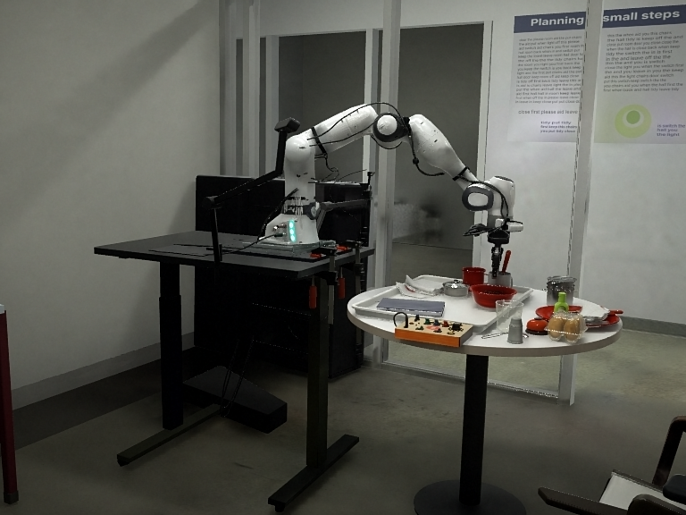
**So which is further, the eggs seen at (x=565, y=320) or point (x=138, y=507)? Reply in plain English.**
It's point (x=138, y=507).

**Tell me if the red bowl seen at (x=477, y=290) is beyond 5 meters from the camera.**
no

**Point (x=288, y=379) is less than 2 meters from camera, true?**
no

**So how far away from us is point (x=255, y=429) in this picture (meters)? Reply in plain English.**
I'd say 3.17 meters.

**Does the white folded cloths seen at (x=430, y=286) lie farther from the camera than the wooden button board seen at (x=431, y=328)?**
yes

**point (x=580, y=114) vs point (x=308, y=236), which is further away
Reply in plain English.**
Point (x=580, y=114) is more distant.

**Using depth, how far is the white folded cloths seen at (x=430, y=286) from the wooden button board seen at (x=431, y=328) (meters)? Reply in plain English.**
About 0.61 meters, straight-line.

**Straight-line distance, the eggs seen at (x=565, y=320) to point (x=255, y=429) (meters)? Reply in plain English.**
Approximately 1.67 meters.

